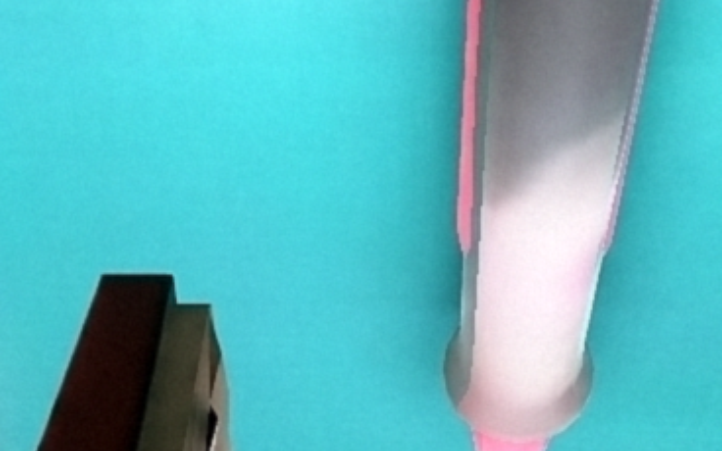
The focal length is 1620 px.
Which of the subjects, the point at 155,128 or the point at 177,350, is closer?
the point at 177,350

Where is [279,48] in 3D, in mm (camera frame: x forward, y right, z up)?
(125, -6, 14)

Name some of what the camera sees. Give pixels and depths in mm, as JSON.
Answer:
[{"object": "red-tipped multimeter probe", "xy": [538, 65], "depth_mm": 106}]

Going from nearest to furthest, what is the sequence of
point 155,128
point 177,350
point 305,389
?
point 177,350, point 155,128, point 305,389

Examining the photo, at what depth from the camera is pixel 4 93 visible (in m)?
0.131

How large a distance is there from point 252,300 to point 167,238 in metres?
0.013

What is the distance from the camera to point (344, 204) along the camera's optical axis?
143 millimetres

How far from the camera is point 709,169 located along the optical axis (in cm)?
13.7

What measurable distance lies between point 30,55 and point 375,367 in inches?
2.24

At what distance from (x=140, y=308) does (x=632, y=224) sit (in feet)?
0.247

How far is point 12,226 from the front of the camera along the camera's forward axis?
0.147 m

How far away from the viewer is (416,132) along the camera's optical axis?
13.4 centimetres

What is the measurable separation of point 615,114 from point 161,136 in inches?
1.63

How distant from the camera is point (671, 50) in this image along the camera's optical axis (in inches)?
4.86

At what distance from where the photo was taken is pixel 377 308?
15.8cm

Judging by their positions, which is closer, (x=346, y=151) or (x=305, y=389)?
(x=346, y=151)

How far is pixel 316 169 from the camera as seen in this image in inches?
5.45

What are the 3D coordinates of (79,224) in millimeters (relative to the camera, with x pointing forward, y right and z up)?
(147, -25, 0)
